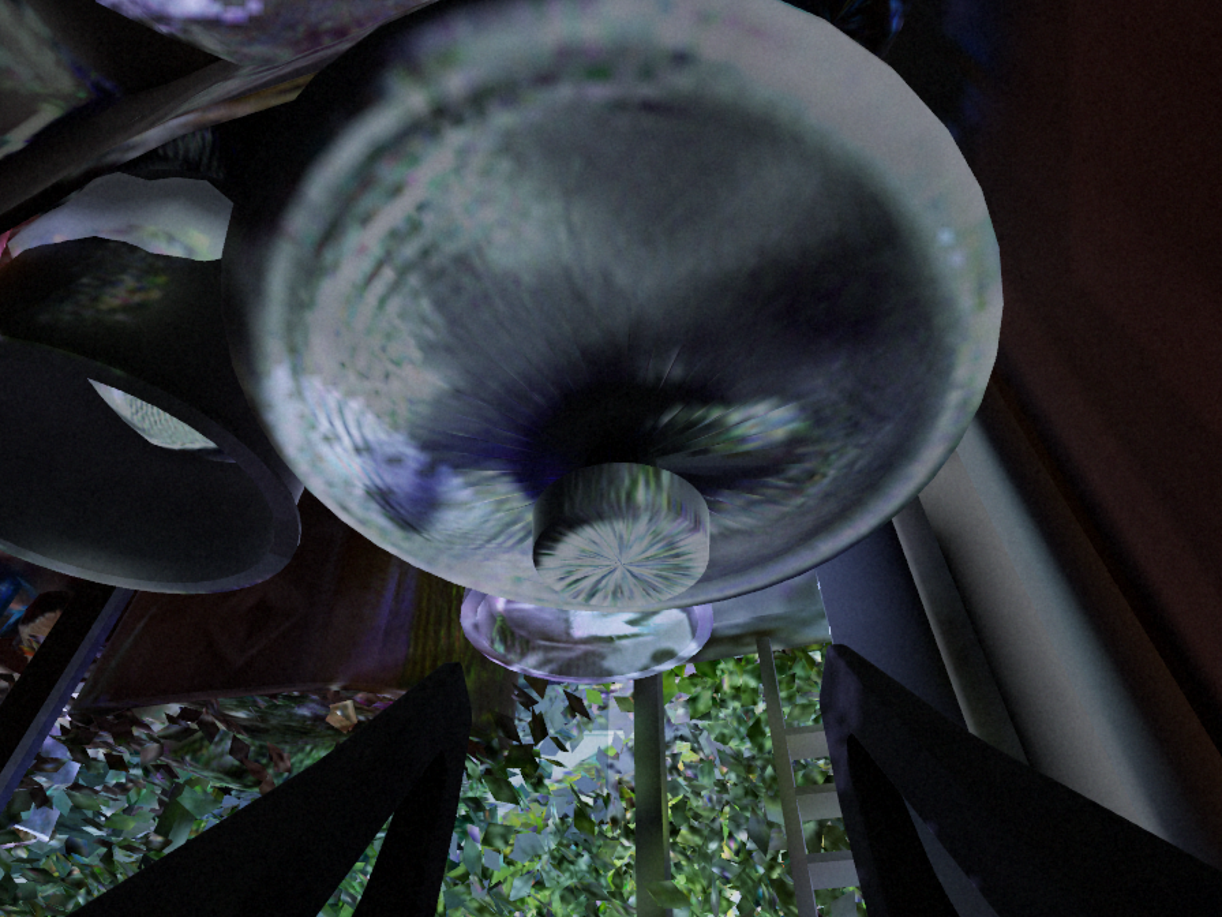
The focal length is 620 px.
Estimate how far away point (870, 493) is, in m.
0.18
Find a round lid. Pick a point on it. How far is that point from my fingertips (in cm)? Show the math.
Where the fingertips would meet: pixel (642, 683), depth: about 11.1 cm
Round lid: pixel (493, 362), depth: about 13.2 cm
Forward = object depth - fingertip depth = 13.2 - 11.1 = 2.1 cm
Right of the fingertips: about -3.2 cm
Down from the fingertips: about -6.2 cm
Straight-line distance = sqrt(forward^2 + right^2 + down^2) = sqrt(2.1^2 + (-3.2)^2 + (-6.2)^2) = 7.3 cm
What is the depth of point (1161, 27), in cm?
15.3
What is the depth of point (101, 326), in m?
0.27
